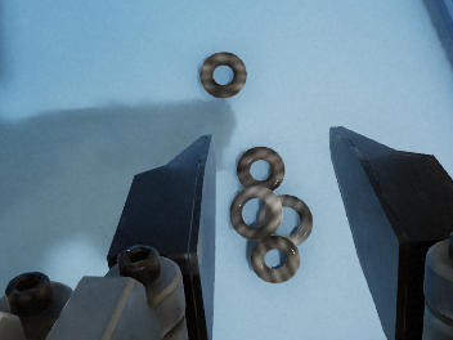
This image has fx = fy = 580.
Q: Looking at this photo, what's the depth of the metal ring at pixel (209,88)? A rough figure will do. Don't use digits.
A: eighteen centimetres
